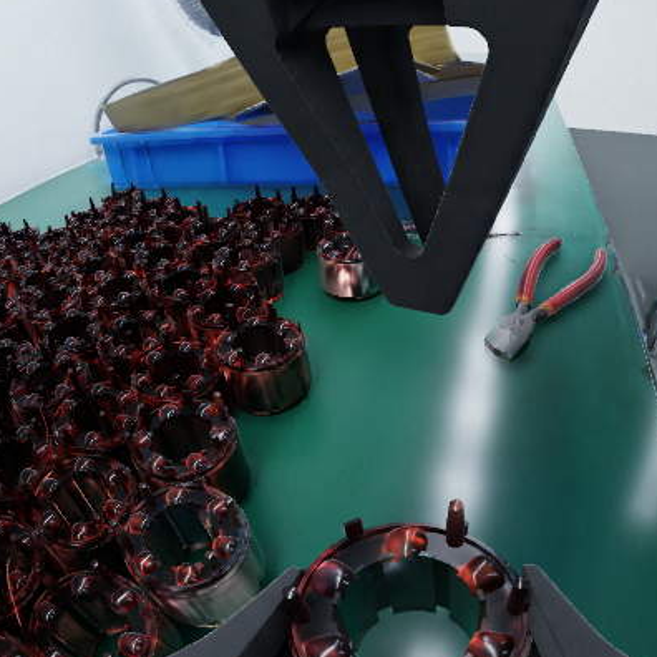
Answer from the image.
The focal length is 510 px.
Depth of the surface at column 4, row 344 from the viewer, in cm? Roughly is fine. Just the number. 28
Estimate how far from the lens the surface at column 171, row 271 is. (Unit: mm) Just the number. 348
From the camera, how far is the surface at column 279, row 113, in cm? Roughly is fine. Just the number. 9
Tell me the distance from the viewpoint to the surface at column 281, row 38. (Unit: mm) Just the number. 75
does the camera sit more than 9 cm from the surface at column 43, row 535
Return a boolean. True
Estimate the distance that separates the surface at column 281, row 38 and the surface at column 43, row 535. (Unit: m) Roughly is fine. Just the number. 0.19
